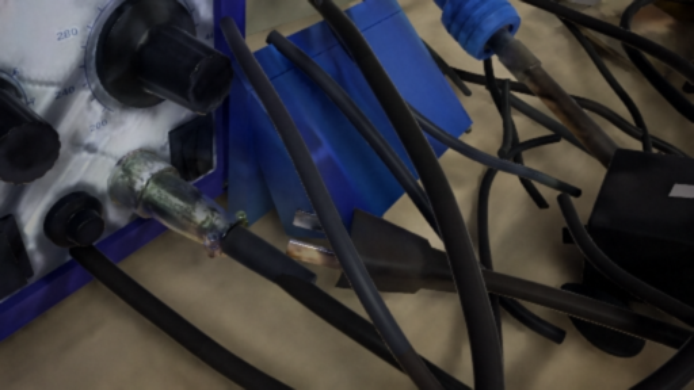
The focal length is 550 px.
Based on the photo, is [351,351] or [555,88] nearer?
[351,351]

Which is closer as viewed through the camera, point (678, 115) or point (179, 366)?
point (179, 366)

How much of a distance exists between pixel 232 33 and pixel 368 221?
62mm

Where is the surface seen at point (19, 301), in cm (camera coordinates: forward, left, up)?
(12.9, 7.7, -2.5)

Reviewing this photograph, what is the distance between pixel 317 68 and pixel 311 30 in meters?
0.02

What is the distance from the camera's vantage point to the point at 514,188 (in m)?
0.22

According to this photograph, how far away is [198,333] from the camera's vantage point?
133mm

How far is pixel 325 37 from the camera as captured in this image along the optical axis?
0.17m

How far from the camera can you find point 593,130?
0.669 feet

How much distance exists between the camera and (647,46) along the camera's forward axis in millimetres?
245

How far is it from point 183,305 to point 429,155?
8.1 cm

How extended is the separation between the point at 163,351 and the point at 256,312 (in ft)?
0.09

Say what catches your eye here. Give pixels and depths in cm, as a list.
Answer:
- blue soldering iron handle (477, 22): 21.8 cm

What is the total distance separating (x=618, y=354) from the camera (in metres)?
0.16

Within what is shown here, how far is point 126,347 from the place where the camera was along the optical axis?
5.54 inches

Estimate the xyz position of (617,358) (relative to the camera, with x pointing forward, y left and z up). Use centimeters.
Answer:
(16.1, -7.9, -4.8)

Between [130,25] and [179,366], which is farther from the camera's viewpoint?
[179,366]

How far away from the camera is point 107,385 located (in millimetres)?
133
